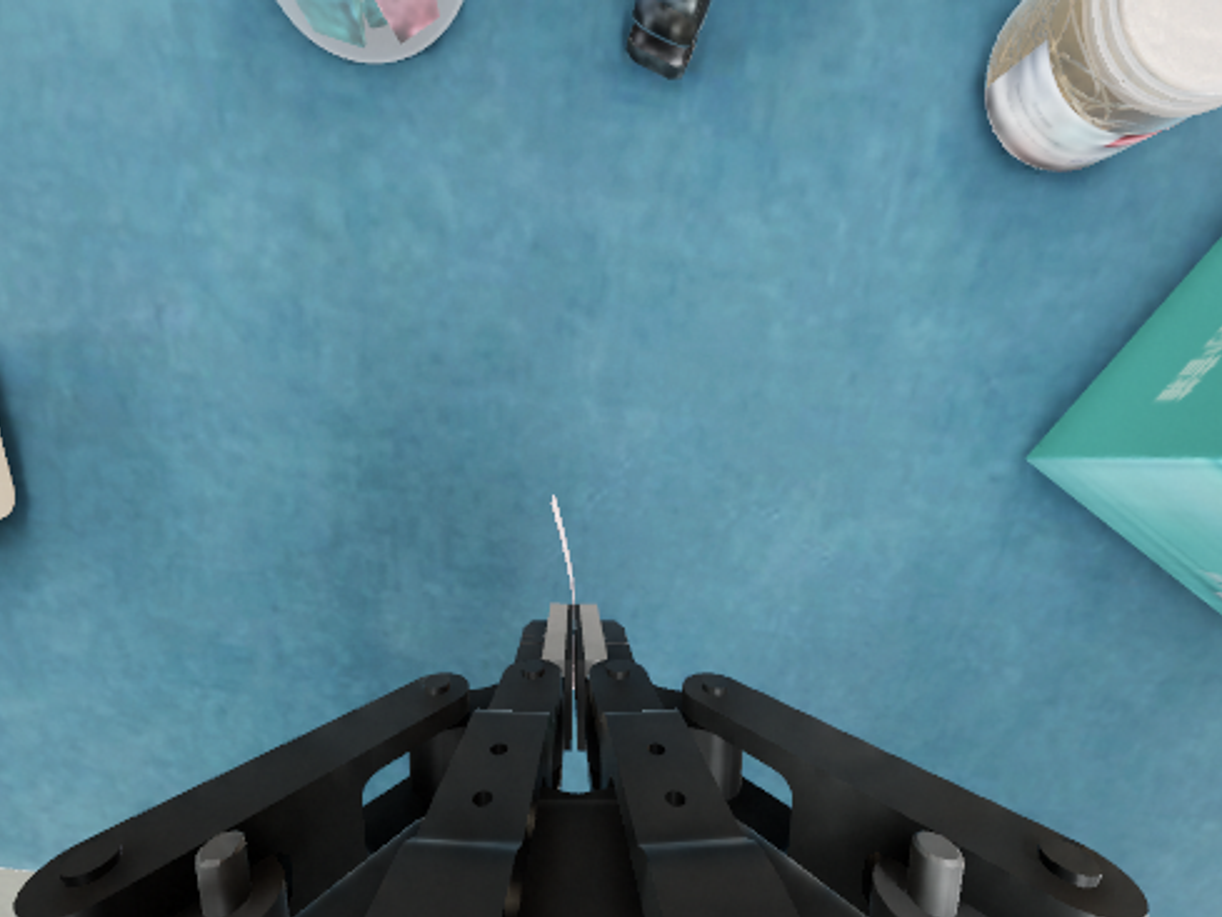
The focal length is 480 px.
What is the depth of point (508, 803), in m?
0.058
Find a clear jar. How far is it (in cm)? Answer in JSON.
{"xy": [1035, 53], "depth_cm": 20.1}
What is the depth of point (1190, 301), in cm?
23.1
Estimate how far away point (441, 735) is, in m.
0.087
